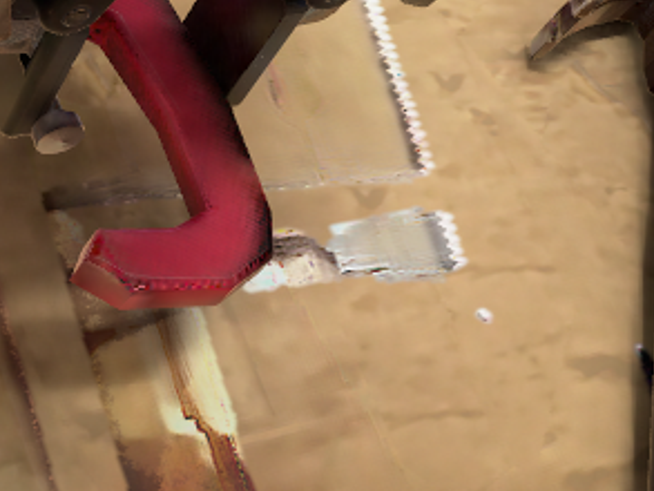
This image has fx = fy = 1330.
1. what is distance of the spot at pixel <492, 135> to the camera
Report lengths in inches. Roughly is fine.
Approximately 14 inches.
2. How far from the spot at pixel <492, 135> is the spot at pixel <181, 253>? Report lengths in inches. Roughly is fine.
Approximately 5 inches.
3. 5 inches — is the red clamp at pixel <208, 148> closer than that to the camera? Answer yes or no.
No.
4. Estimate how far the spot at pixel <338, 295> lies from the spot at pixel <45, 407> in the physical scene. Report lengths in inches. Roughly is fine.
Approximately 3 inches.
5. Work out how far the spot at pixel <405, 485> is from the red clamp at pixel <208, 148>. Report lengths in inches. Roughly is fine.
Approximately 3 inches.
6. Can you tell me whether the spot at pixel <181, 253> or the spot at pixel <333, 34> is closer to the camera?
The spot at pixel <181, 253>.
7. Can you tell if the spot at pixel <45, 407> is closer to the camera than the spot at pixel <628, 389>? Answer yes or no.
Yes.
